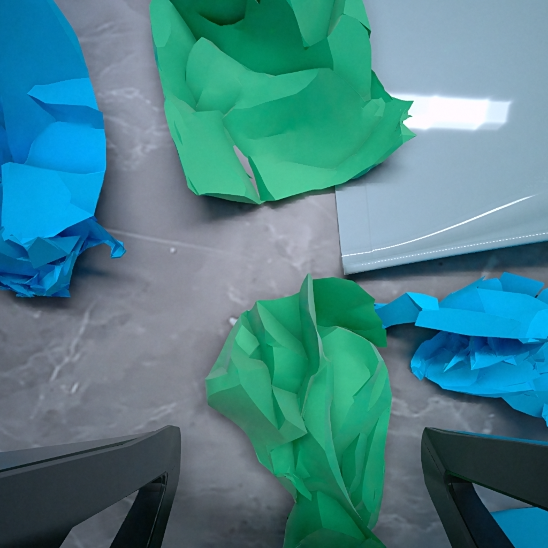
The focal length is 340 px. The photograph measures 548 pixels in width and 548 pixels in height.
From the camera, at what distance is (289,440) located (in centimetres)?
9.5

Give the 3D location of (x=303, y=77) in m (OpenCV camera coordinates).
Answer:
(0.009, -0.060, 0.105)

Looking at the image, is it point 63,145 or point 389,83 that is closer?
point 63,145

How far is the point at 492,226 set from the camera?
11.7cm

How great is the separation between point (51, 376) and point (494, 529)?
0.457ft

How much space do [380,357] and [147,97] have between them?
11.9 centimetres

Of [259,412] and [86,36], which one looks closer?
[259,412]

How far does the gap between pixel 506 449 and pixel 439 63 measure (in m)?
0.118

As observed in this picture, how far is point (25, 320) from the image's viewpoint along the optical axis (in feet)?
0.405

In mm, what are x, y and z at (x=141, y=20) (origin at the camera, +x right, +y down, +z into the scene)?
(-46, -88, 120)

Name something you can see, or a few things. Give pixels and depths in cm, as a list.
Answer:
- blue paper scrap (497, 339): 10.1 cm
- green paper scrap (312, 432): 10.0 cm

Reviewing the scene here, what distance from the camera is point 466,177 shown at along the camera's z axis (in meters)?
0.119

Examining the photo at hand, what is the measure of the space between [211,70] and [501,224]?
11.0 cm

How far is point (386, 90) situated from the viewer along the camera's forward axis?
11.8 centimetres

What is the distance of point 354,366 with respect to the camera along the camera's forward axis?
0.110 meters

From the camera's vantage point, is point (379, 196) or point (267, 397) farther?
point (379, 196)

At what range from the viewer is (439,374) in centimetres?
11.7

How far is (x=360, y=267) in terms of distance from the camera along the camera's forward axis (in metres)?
0.112
